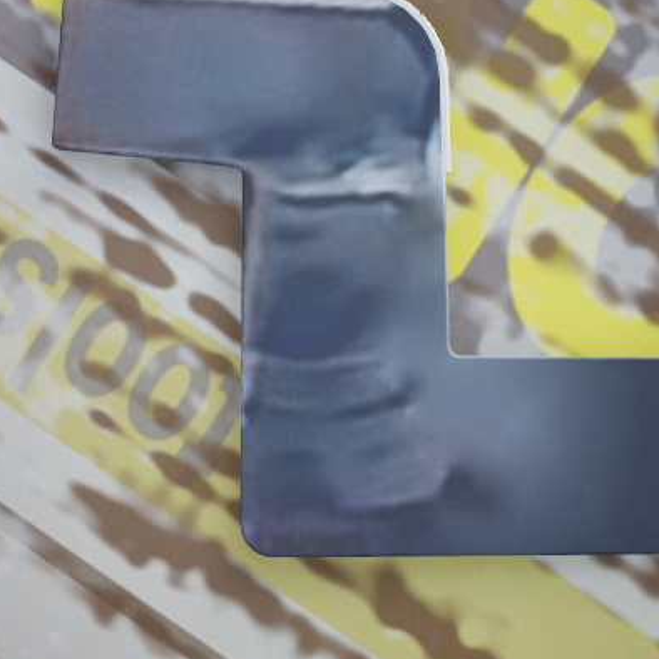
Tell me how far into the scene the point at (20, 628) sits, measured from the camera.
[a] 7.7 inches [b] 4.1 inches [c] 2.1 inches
a
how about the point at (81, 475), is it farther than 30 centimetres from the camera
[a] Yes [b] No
b
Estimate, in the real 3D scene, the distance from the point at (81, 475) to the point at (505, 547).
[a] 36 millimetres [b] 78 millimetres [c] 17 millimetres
b
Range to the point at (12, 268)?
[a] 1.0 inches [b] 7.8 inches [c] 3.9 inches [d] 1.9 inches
b
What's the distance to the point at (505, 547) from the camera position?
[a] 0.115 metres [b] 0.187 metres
b
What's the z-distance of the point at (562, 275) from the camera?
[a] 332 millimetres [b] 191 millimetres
b
